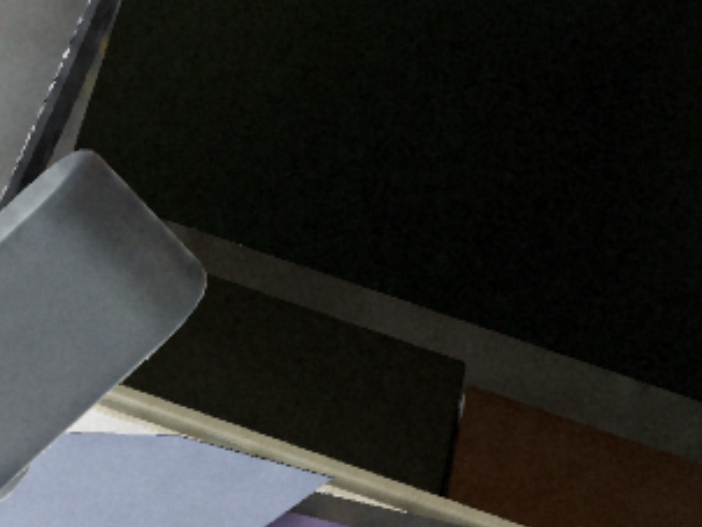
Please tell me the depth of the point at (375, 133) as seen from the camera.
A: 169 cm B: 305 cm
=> A: 169 cm
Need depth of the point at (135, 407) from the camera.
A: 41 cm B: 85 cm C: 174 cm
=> B: 85 cm
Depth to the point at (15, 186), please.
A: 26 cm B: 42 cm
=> B: 42 cm
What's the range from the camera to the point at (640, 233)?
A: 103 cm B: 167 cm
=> B: 167 cm
